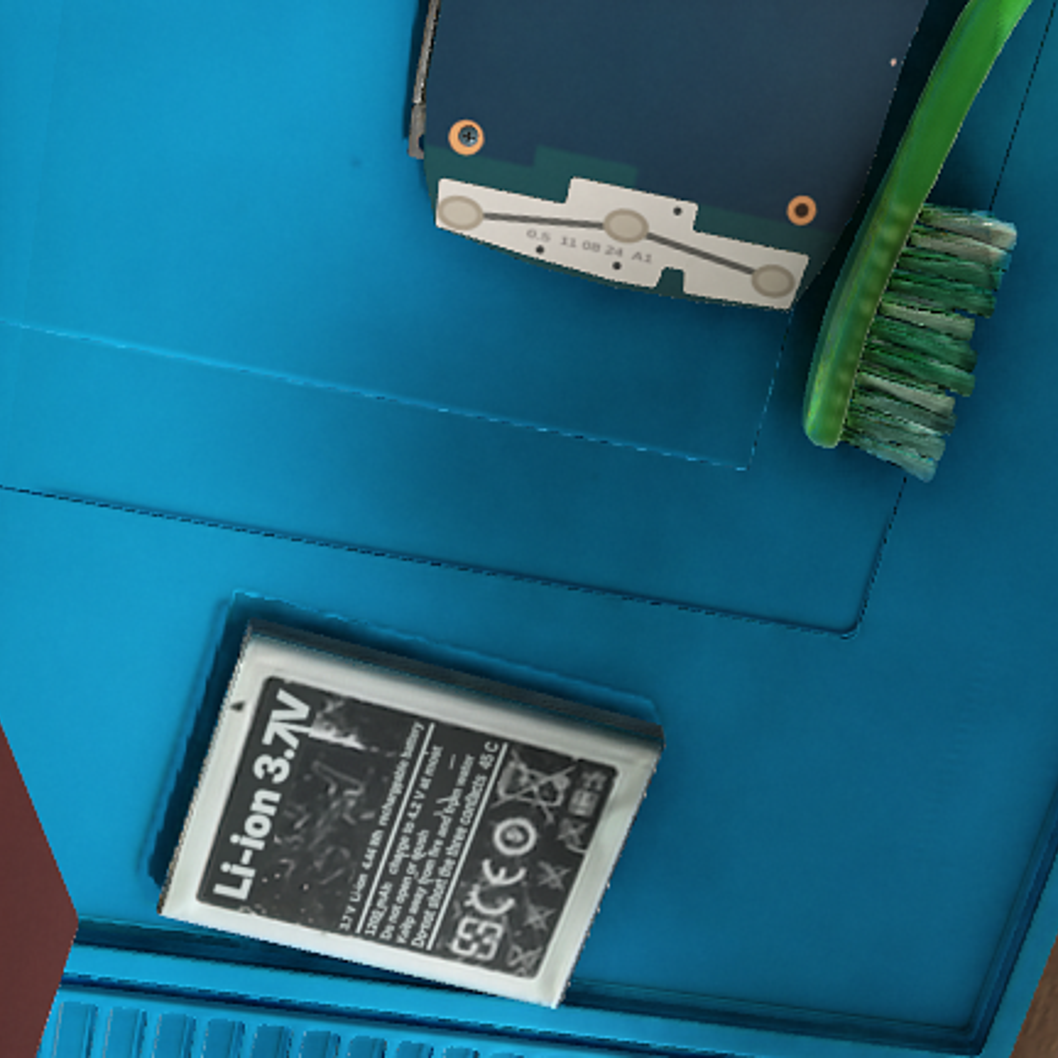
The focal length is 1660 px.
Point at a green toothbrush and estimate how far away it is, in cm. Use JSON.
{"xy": [907, 371], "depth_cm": 19.6}
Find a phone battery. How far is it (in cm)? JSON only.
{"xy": [351, 750], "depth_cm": 21.2}
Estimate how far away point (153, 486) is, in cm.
20.2
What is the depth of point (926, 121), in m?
0.189
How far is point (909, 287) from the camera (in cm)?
19.3
